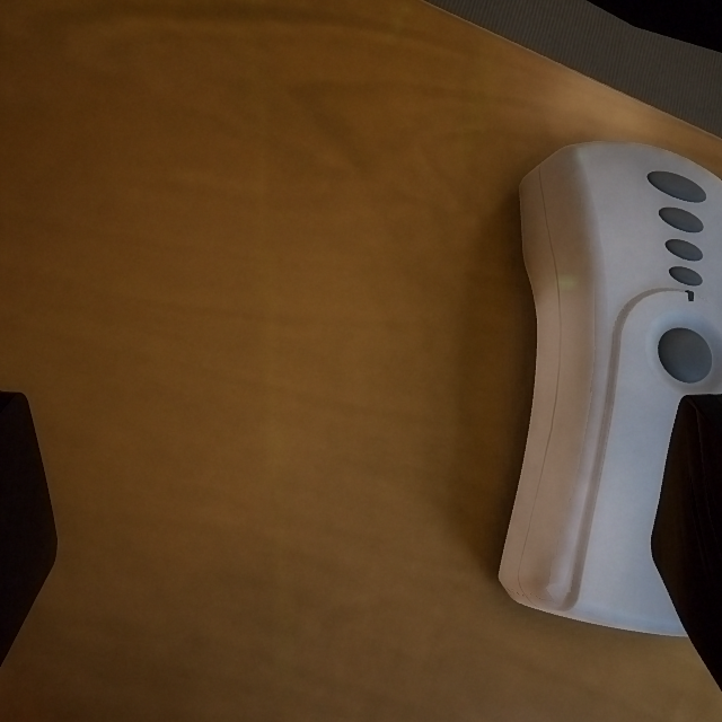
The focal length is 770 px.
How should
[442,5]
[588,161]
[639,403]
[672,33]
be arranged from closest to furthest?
[639,403]
[588,161]
[672,33]
[442,5]

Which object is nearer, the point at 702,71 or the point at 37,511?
the point at 37,511

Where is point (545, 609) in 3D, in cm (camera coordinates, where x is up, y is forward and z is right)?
(-6.0, 18.6, 4.5)

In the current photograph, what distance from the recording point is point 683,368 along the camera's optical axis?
18.6 cm

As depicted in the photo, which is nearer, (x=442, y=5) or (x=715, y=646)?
(x=715, y=646)

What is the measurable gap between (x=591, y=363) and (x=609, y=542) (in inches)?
1.65

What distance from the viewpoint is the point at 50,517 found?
8.5cm

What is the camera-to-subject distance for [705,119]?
1.282 meters

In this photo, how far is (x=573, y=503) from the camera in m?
0.180

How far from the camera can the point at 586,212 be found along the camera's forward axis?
0.197 m

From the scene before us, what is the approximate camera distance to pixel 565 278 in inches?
7.84

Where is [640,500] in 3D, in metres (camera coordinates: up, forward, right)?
(-0.033, 0.180, 0.066)

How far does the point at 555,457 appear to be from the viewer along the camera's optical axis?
0.615ft

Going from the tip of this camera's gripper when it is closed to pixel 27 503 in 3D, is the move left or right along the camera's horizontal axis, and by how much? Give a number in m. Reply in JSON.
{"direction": "left", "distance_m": 0.034}

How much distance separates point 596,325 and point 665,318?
0.018 m

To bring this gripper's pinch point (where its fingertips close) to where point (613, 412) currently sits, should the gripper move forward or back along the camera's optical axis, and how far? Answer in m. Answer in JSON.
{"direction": "forward", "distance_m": 0.091}

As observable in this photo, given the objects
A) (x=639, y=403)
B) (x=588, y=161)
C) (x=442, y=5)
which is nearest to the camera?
(x=639, y=403)

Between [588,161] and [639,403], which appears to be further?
[588,161]

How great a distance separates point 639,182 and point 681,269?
2.7 cm

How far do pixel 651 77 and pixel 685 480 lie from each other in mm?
1361

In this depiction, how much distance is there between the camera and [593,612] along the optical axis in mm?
177

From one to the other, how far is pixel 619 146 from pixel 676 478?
0.502 ft

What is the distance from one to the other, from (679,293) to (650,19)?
11.45 inches

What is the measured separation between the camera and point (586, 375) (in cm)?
18.5

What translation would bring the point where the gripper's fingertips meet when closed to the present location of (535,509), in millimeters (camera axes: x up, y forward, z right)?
(-27, 99, 43)

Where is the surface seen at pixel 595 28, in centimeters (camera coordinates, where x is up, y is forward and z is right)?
(54.5, 125.9, 38.4)

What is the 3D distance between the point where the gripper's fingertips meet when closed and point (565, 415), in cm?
11.1
